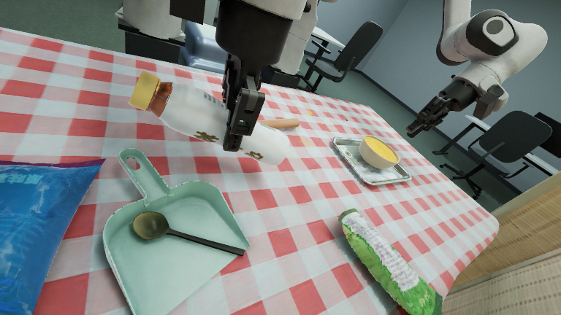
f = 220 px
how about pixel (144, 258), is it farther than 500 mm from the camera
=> nope
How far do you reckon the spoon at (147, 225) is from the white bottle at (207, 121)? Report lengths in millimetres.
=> About 141 mm, straight-line.
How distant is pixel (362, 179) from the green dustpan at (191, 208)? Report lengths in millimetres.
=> Roughly 409 mm in a straight line.
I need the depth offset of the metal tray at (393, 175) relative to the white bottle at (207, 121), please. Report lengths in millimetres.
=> 378 mm farther.
